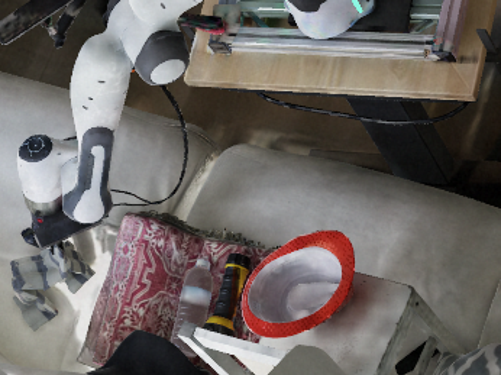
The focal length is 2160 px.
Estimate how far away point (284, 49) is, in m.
4.227
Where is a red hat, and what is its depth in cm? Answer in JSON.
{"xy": [270, 303], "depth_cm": 411.0}
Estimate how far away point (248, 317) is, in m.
4.062
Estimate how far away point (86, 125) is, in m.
4.128
